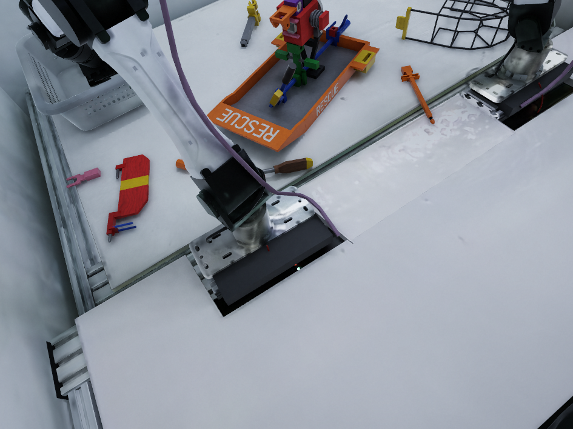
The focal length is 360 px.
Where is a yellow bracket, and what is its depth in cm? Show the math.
Location: (255, 21)
Edges: (247, 44), (256, 1)
Span in pixels = √((256 - 247)² + (44 - 1)²) = 44 px
Real span ≈ 11.7 cm
Distance from the camera = focal length · real span / span in pixels = 360 · 11.7 / 44 = 95.7 cm
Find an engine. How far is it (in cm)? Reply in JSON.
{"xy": [307, 12], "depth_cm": 68.4}
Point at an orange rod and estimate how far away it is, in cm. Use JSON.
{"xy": [410, 77], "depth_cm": 77.7}
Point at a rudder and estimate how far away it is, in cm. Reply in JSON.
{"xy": [132, 204], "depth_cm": 66.7}
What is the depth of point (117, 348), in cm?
52.6
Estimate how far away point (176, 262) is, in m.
0.59
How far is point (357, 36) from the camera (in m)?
0.91
